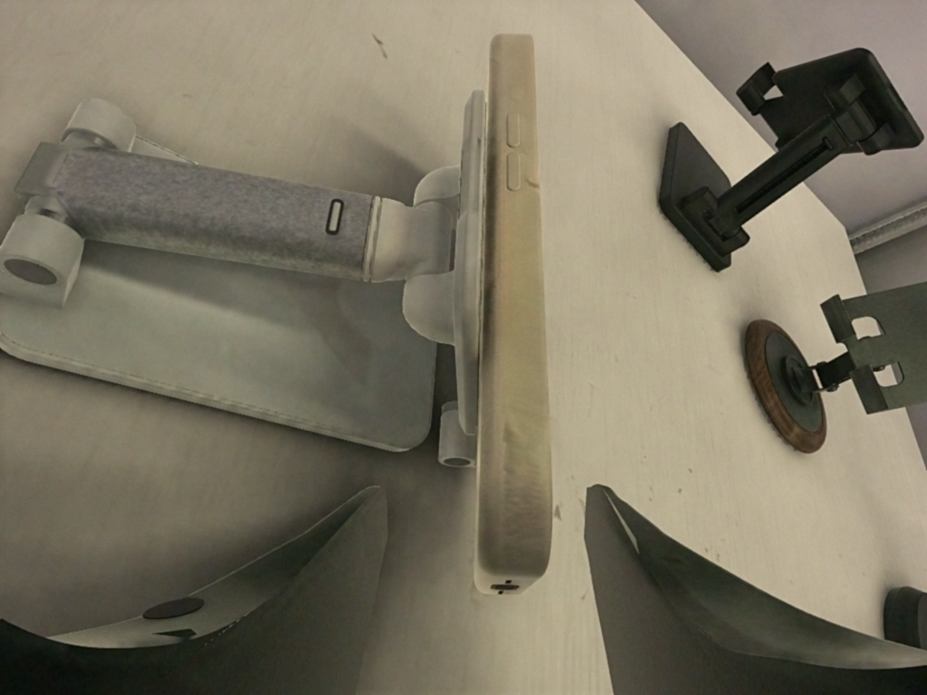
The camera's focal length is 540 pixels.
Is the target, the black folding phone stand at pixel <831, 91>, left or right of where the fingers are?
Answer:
Right
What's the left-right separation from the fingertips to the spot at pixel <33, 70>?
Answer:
Left: 121 mm
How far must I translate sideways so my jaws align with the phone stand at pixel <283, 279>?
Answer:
Left: 59 mm
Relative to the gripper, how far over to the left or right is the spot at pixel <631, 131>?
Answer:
Right: 98 mm
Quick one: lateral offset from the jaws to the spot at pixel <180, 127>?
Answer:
Left: 93 mm
